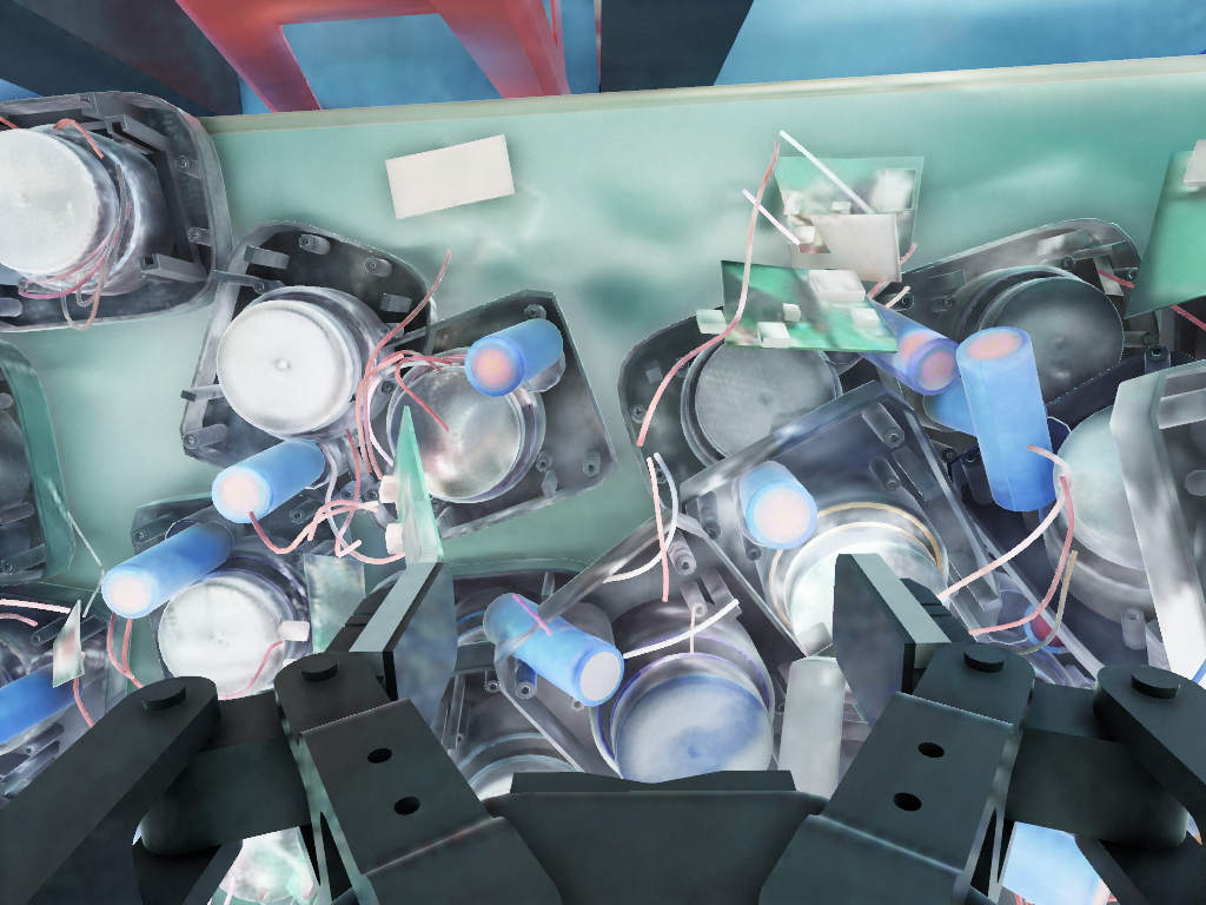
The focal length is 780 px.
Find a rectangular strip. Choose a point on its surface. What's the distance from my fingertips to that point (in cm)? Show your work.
Where the fingertips would meet: at (642, 599), depth ≈ 15.3 cm
Rectangular strip: at (488, 176), depth ≈ 33.1 cm
Forward = object depth - fingertip depth = 33.1 - 15.3 = 17.8 cm
Right of the fingertips ≈ -5.6 cm
Down from the fingertips ≈ -14.5 cm
Straight-line distance = √(forward² + right² + down²) = √(17.8² + (-5.6)² + (-14.5)²) = 23.6 cm
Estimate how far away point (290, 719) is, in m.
0.10
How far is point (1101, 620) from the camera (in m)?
0.25
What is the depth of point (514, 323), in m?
0.35
